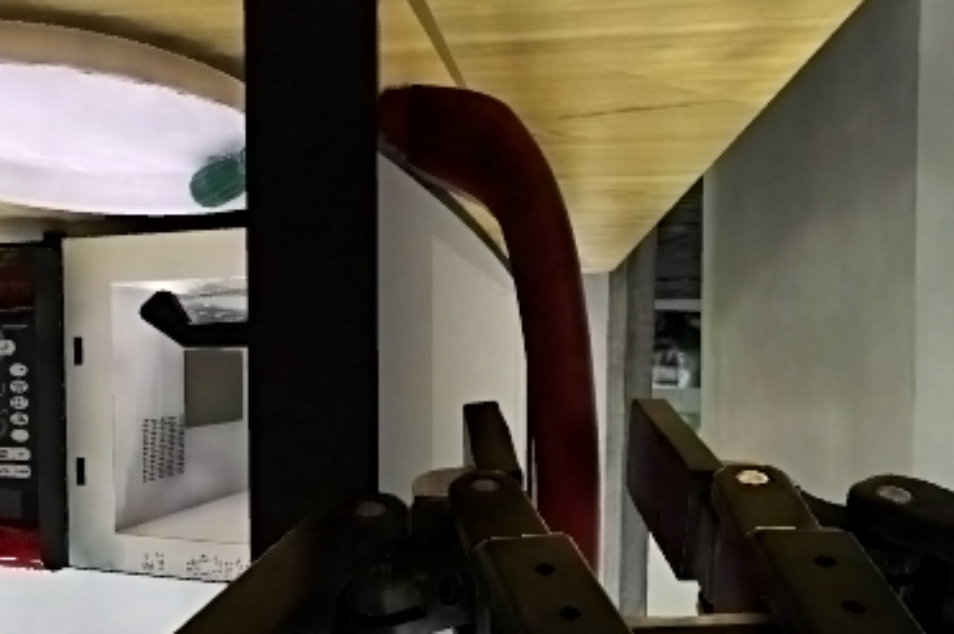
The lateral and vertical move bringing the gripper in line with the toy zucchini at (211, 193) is 15.1 centimetres left and 1.1 centimetres up.
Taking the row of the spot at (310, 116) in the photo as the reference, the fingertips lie below it.
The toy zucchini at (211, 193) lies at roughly 46.8 centimetres from the camera.
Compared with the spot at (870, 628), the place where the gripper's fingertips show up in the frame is higher.
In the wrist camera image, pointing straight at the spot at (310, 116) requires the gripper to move up.
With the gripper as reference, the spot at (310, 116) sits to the left.
